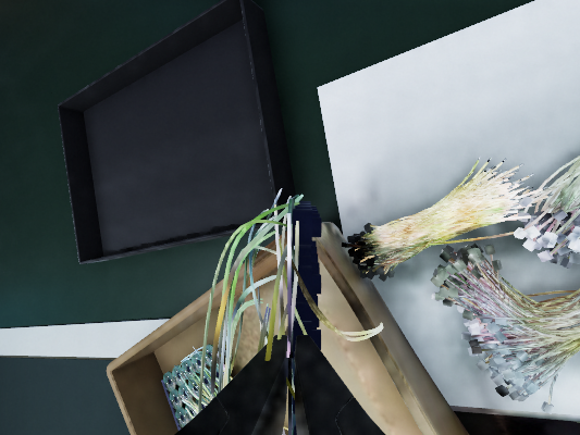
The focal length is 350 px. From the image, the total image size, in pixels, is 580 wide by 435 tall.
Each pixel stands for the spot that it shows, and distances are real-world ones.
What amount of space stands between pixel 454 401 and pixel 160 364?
0.296 m

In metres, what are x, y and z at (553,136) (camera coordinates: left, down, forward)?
(-0.156, -0.048, 0.197)

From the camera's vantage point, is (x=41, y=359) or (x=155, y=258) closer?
(x=155, y=258)

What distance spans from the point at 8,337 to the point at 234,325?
2.165 ft

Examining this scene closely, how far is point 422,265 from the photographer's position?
0.239 meters

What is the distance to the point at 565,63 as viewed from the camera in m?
0.193

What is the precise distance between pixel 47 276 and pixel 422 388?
52.1 centimetres

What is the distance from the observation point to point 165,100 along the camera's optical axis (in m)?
0.367

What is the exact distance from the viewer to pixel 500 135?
0.693ft

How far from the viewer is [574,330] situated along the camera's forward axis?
6.70 inches

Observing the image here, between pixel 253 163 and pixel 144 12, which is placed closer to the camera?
pixel 253 163

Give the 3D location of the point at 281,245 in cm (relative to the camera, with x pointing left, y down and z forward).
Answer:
(0.3, 1.0, 12.2)

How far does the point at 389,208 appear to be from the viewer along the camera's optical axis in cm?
25.0

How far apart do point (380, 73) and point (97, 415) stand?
0.520 metres

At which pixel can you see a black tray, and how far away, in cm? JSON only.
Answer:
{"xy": [158, 149], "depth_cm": 37.6}

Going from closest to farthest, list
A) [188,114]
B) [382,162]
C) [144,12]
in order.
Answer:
[382,162], [188,114], [144,12]

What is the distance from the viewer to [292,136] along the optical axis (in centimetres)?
29.3

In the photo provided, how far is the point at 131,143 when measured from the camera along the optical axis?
1.309 ft
